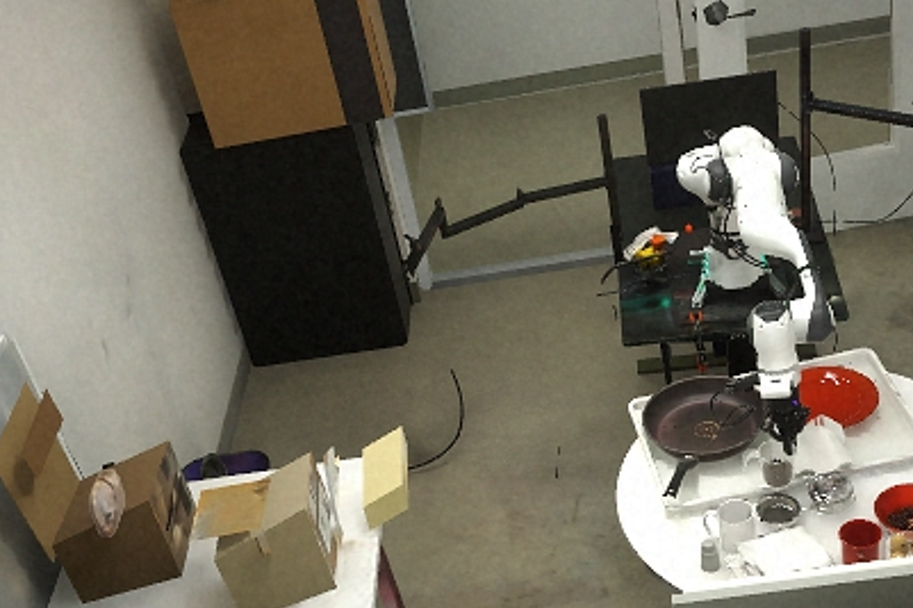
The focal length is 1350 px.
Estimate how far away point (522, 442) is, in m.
4.623
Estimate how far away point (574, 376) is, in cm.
487.3
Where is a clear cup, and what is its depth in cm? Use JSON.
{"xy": [782, 470], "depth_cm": 298.9}
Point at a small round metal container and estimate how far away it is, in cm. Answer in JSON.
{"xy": [772, 515], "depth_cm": 309.8}
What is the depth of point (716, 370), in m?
4.767
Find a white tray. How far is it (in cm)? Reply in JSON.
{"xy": [866, 440], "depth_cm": 324.6}
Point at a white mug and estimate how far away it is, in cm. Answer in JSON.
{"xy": [731, 522], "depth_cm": 305.5}
